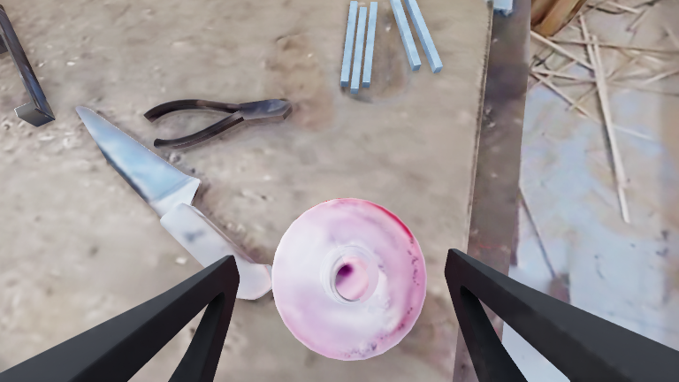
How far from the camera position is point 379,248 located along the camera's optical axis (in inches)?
2.90

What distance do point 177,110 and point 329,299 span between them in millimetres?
308

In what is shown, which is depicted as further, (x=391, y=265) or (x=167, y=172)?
(x=167, y=172)

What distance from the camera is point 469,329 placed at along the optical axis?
0.094 meters

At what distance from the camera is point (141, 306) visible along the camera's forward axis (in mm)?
71

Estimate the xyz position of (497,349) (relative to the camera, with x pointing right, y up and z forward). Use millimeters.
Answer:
(52, -52, 88)

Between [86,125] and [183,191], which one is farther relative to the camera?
[86,125]

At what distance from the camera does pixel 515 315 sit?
0.070 m

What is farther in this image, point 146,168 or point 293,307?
point 146,168

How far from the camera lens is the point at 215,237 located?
24.4 centimetres

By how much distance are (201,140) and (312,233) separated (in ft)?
0.834

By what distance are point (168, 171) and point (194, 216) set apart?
0.061m

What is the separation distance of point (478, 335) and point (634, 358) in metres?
0.048

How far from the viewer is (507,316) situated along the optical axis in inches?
2.89

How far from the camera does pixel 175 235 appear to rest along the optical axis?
245 mm

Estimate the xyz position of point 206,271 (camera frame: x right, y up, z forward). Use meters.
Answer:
(-0.046, -0.028, 0.092)

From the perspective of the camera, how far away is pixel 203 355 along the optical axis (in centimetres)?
8.9
